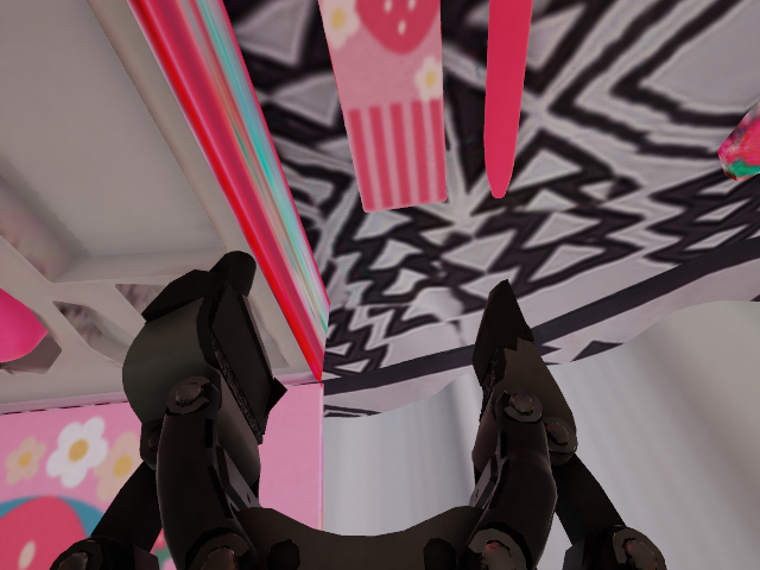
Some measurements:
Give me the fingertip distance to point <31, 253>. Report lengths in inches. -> Straight-line range from the fingertips to point <31, 253>: 5.7 inches.
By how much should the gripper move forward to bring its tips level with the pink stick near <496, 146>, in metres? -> The approach-axis offset between the TCP and the pink stick near <496, 146> is 0.064 metres.
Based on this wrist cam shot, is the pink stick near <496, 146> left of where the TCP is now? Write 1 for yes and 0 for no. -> 0
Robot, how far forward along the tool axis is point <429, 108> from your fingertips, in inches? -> Only counting the approach direction, point <429, 108> is forward of the fingertip plane by 2.4 inches.
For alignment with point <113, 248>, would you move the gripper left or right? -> To grasp point <113, 248>, the jaws have to slide left.
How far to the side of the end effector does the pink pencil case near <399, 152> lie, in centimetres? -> The sideways correction needed to align the end effector with the pink pencil case near <399, 152> is 1.1 centimetres right.
